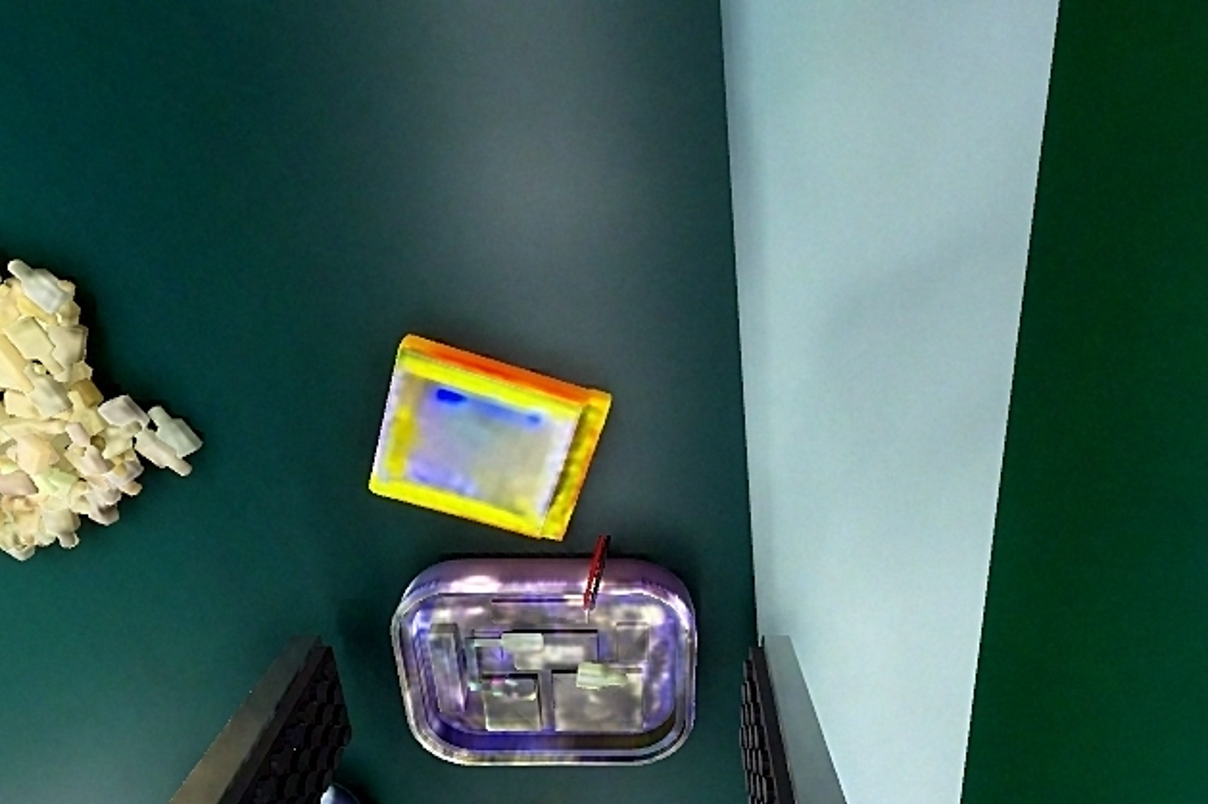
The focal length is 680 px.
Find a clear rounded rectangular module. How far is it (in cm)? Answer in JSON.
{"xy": [627, 718], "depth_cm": 12.1}
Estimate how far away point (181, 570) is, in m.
0.117
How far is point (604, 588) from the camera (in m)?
0.106
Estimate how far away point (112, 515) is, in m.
0.108
